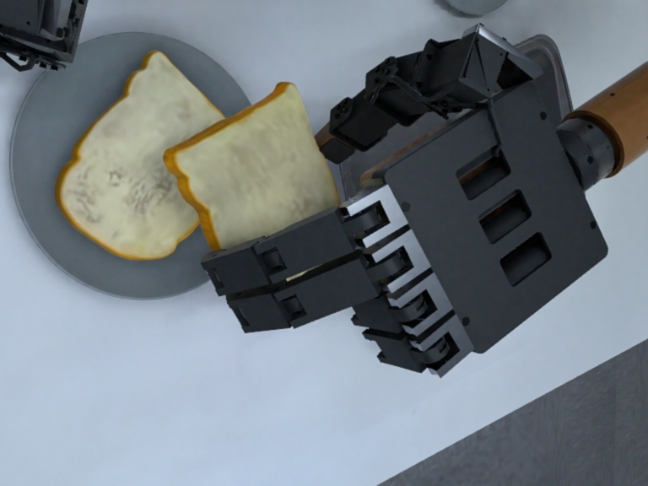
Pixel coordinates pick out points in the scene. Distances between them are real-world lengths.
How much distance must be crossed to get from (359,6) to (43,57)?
1.302 ft

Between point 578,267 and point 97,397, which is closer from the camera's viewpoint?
point 578,267

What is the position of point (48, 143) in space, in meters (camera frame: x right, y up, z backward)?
(-0.196, 0.071, -0.445)

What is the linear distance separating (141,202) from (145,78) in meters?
0.09

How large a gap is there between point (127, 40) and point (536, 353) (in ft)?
2.13

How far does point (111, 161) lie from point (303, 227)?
0.19 metres

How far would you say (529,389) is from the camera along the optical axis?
2.763 feet

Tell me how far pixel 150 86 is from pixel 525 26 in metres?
0.50

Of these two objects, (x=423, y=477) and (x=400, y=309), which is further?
(x=423, y=477)

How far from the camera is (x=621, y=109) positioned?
39.9 cm

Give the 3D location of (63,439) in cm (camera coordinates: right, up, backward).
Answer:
(-19.9, -15.0, -47.8)

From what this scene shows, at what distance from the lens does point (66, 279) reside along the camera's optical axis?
18.46 inches

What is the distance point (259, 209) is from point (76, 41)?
0.17 meters

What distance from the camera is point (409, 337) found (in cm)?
36.9

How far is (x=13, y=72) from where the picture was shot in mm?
435

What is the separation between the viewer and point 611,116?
0.40 meters

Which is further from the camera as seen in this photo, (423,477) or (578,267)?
(423,477)

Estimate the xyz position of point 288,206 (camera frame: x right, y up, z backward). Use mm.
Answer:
(-25, 27, -454)

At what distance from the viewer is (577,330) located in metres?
0.90

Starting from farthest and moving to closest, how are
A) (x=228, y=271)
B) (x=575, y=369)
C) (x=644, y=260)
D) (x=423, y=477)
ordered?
(x=423, y=477), (x=644, y=260), (x=575, y=369), (x=228, y=271)

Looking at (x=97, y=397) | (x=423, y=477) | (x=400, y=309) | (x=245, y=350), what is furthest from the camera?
(x=423, y=477)

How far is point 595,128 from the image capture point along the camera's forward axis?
1.296 ft

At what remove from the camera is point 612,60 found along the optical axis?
0.89m
